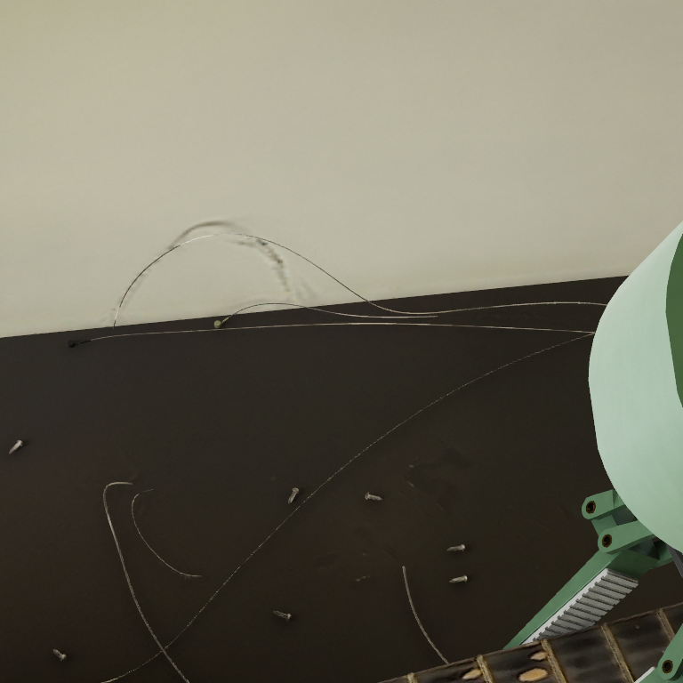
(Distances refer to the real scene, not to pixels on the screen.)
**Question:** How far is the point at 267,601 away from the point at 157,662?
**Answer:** About 6.6 centimetres apart.

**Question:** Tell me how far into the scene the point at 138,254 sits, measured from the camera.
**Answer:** The depth is 123.2 centimetres.

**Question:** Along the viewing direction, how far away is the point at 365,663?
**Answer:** 111.0 centimetres.

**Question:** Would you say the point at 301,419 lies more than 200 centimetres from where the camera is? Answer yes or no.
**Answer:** No.

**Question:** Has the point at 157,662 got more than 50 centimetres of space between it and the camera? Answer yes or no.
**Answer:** Yes.

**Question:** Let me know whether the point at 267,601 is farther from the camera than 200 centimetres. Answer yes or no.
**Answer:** No.

